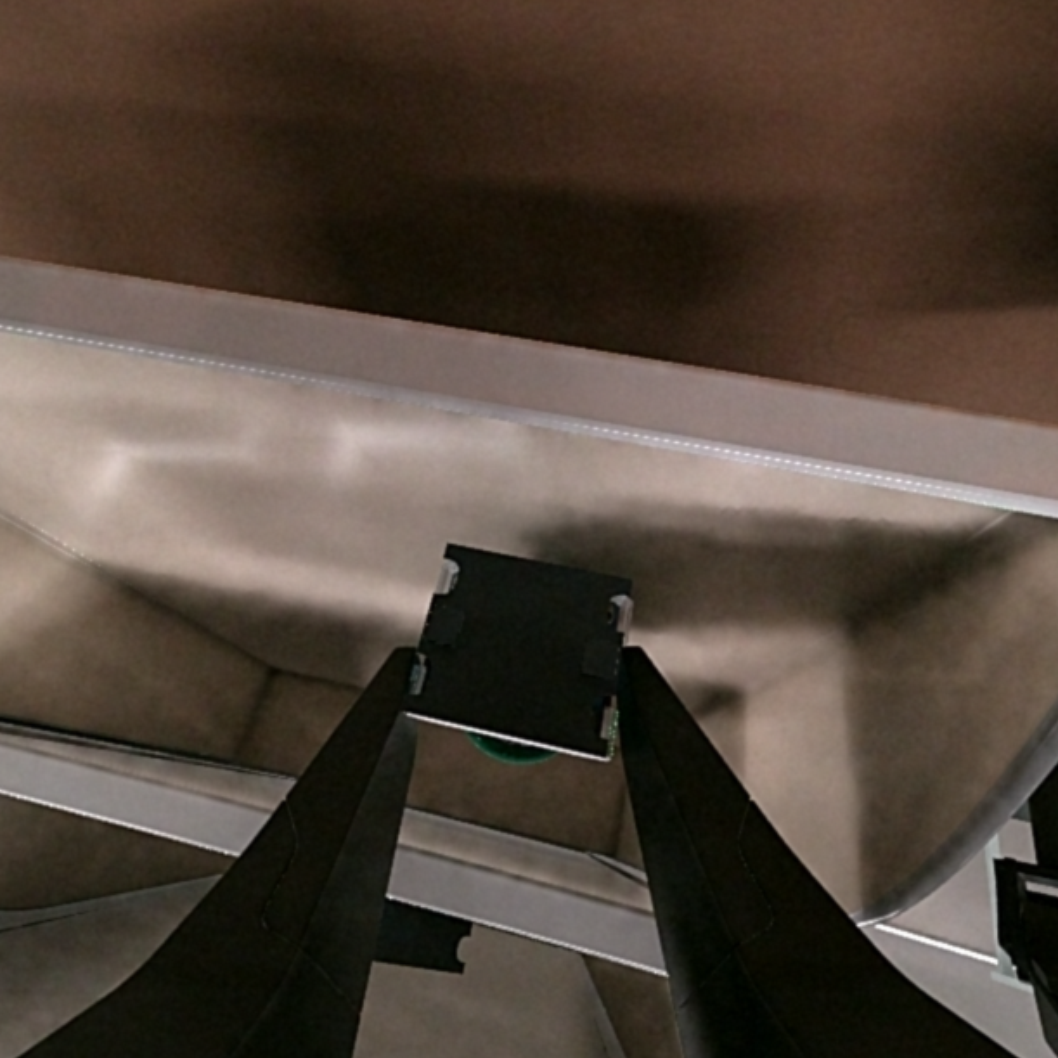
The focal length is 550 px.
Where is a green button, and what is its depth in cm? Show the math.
Pixel: (499, 636)
Opposite edges: (420, 640), (618, 680)
Apparent size = sqrt((618 - 420)**2 + (680 - 640)**2) = 202 px
True size ~ 3.2 cm
Distance from the camera = focal length * true size / apparent size = 550 * 3.2 / 202 = 8.7 cm
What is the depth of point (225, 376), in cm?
8.7
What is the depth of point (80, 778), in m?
0.152
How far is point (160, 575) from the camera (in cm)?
21.4
